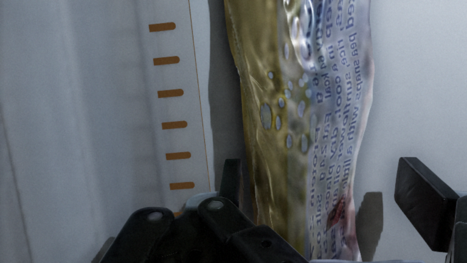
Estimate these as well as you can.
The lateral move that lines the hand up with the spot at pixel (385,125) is 3 cm to the right.
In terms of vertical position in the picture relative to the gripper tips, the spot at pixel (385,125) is further up.
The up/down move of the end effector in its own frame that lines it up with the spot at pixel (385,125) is 2 cm up.
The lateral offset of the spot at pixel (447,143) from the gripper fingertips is 6 cm to the right.
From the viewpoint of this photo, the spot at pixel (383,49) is 17 cm away.
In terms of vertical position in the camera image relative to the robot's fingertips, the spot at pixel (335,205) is further down.
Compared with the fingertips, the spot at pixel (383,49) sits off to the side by 3 cm to the right.
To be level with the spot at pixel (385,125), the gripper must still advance 1 cm.
